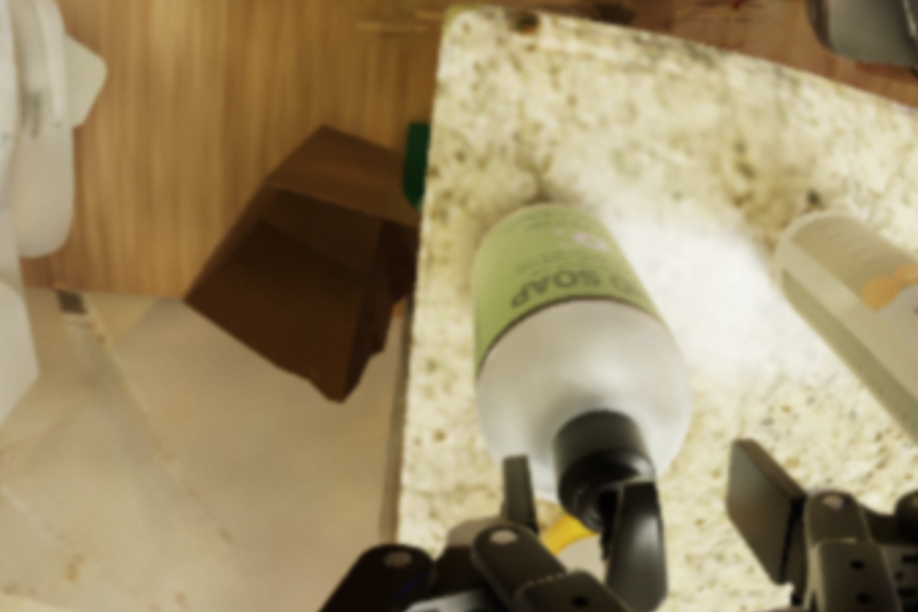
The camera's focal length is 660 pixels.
What's the vertical misalignment between the gripper heading and the spot at pixel <556, 301>, seen in the wrist cam in cm? Round it.
4 up
What left-right shift would put the TCP in line with the soap pump bottle at <542, 353> in cm? Round it.
2 to the left
Looking at this frame, how far are the fingertips from the spot at pixel <561, 361> in cm? Round it.
4
What's the straight-line gap from fingertip to the spot at pixel <553, 345> in cm? Round it.
4
